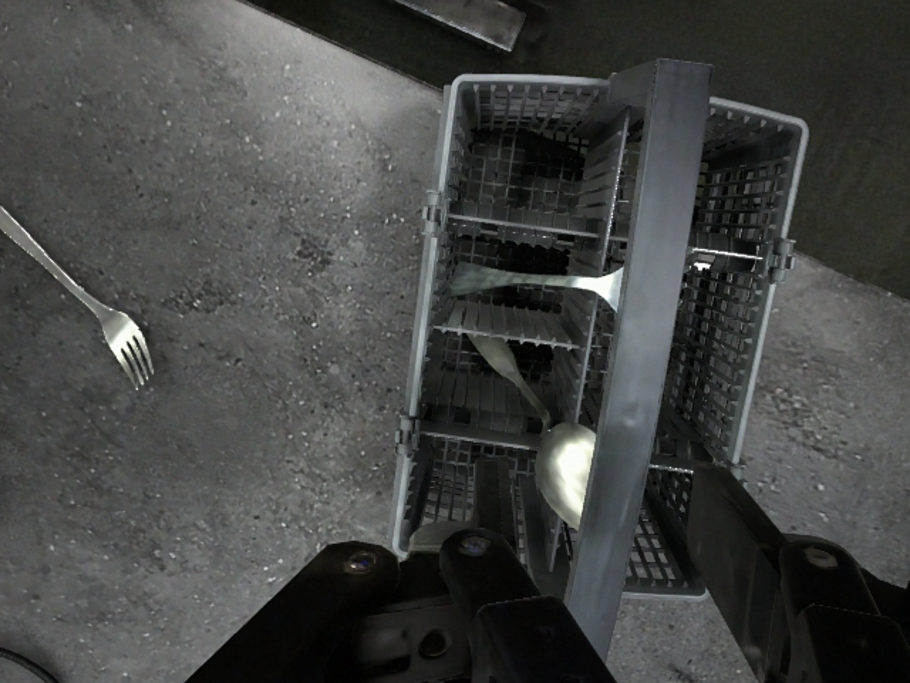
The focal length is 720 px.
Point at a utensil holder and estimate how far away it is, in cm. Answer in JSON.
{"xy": [643, 346], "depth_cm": 21.2}
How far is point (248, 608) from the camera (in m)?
0.47
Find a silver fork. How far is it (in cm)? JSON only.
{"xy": [113, 320], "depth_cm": 44.1}
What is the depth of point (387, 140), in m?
0.42
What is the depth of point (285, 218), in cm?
42.8
